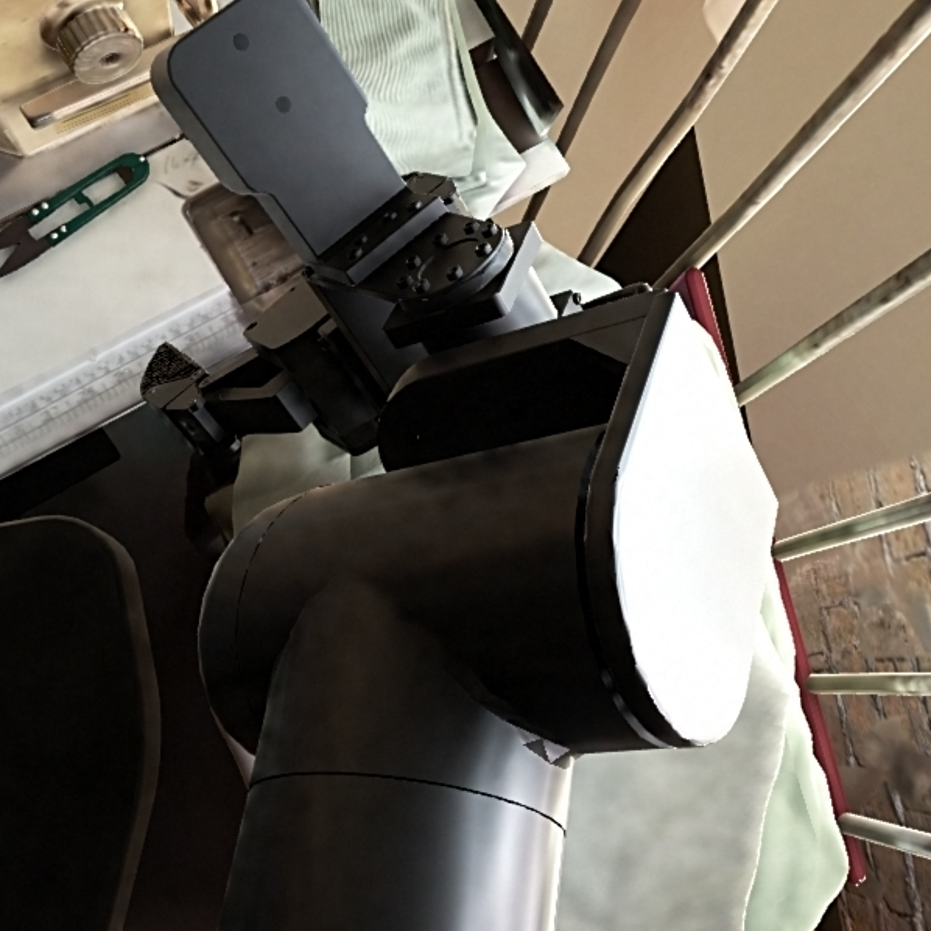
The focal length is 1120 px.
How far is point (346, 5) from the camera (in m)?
0.728
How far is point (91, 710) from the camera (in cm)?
117.4
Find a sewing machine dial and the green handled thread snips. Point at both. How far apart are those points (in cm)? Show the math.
Sewing machine dial: at (98, 33), depth ≈ 63.1 cm
Green handled thread snips: at (137, 175), depth ≈ 74.8 cm
Offset across the image ≈ 4.7 cm
Depth offset = 74.8 − 63.1 = 11.7 cm
Total distance = √(offset across the image² + depth offset²) = √(4.7² + 11.7²) = 12.6 cm
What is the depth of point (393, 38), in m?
0.730
